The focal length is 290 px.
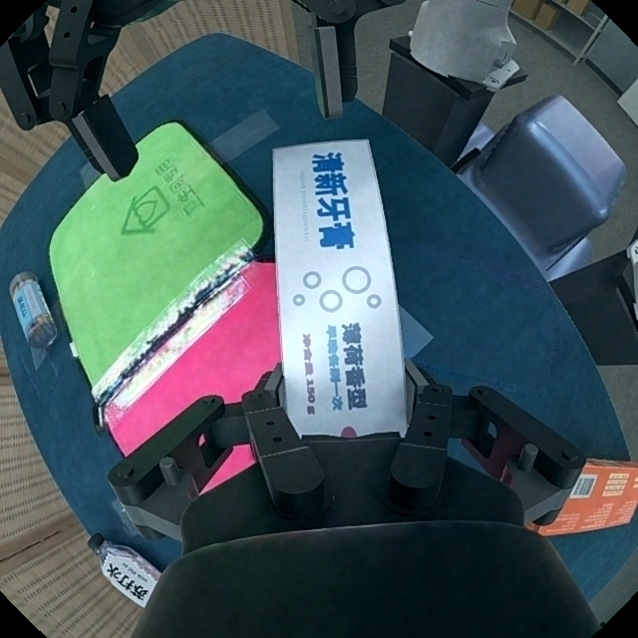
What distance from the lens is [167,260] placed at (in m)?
0.284

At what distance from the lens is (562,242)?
13.77 inches

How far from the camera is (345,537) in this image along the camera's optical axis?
2.4 cm

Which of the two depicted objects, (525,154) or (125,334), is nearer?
(125,334)

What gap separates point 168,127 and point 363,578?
47.8cm

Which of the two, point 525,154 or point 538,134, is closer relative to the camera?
point 538,134

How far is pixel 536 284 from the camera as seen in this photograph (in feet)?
0.849

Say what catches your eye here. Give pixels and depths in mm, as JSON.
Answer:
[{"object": "clear small jar", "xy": [46, 328], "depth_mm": 261}, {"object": "green mat", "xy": [125, 278], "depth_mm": 286}, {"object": "long white box", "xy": [340, 264], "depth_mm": 136}, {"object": "clear drink bottle", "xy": [127, 563], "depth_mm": 203}]

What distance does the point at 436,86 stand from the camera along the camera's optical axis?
1.030ft

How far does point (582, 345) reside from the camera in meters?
0.245

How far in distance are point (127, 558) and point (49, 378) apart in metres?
0.269

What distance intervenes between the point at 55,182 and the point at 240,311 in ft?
1.582

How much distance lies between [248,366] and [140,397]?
136 millimetres

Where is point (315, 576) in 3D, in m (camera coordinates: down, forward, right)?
(0.023, 0.019, 0.000)

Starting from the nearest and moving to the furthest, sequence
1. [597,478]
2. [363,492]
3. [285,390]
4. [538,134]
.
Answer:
1. [363,492]
2. [285,390]
3. [597,478]
4. [538,134]

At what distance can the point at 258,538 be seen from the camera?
0.026 m

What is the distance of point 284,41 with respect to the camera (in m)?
0.710

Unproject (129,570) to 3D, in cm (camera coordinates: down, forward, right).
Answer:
(30.2, 19.6, -22.8)
